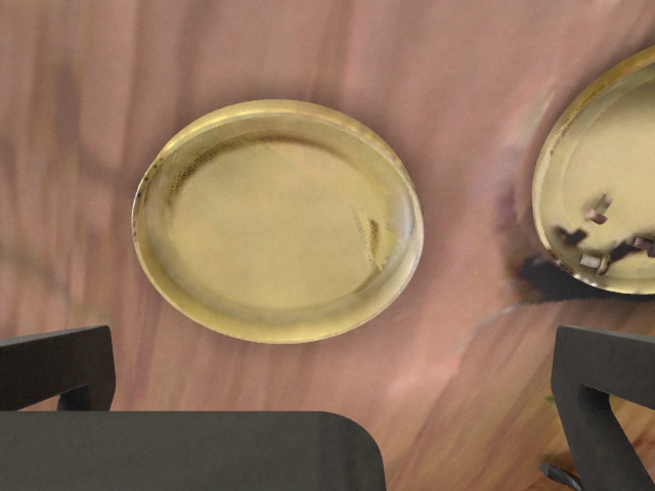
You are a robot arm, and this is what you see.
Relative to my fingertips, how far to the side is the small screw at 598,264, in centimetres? right: 6.8
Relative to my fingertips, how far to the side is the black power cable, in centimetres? right: 8.1
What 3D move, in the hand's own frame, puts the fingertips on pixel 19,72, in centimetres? left: 6.7 / up: 5.4 / forward: 2.6
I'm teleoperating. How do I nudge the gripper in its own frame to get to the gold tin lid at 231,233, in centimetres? left: 2.5 / up: 1.4 / forward: 3.8
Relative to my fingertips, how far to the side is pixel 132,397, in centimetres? left: 6.2
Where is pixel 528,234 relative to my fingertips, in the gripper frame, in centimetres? right: 5.1 / up: 1.2 / forward: 4.3
